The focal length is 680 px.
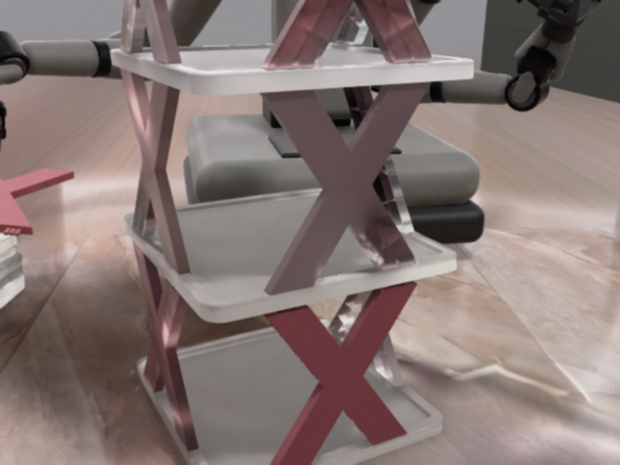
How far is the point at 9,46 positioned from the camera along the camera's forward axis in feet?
3.418

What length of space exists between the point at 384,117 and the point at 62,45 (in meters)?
0.749

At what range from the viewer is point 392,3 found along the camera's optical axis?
0.541m

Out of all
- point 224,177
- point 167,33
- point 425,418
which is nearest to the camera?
point 167,33

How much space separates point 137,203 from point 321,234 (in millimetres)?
230

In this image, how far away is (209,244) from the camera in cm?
68.9

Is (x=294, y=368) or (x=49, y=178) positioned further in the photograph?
(x=49, y=178)

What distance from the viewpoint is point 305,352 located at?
0.599m

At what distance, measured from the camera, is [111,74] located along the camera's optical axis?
1.186m

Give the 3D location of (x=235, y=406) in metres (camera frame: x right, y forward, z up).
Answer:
(-0.081, 0.746, -0.191)

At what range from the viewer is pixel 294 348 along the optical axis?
1.941 ft

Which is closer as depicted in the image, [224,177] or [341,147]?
[341,147]

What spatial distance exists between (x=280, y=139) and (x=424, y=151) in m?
0.248

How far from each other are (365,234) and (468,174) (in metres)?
0.567

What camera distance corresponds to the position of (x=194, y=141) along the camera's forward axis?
1.246 m

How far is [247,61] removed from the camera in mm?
625

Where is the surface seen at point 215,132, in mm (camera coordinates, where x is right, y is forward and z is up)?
(-175, 1260, 186)
